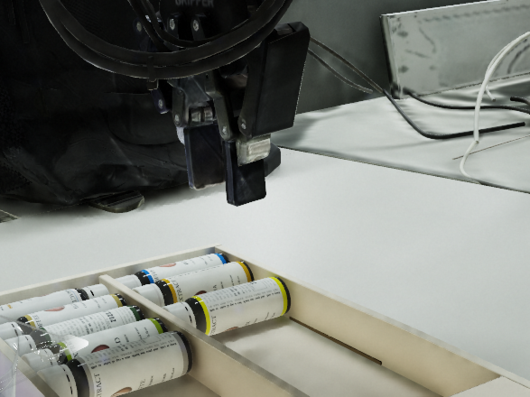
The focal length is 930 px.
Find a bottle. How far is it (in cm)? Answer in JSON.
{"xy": [254, 307], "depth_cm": 53.4}
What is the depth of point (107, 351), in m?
0.461
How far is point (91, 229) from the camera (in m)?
0.767
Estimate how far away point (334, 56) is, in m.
1.269
